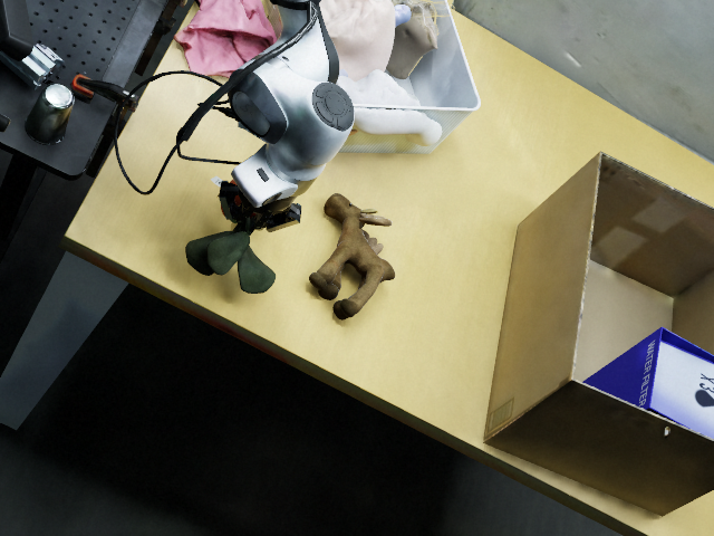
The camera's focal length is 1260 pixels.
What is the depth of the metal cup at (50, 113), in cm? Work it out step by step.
Physical span ≈ 5.5 cm
Edges: (34, 105), (67, 122)
Span in the image = √((67 − 34)² + (122 − 105)²) = 37 px
Distance = focal length × physical span ÷ span in the image = 1260 × 5.5 ÷ 37 = 187.3 cm
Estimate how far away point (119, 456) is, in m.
2.582
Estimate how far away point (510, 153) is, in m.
2.425
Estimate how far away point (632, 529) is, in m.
2.133
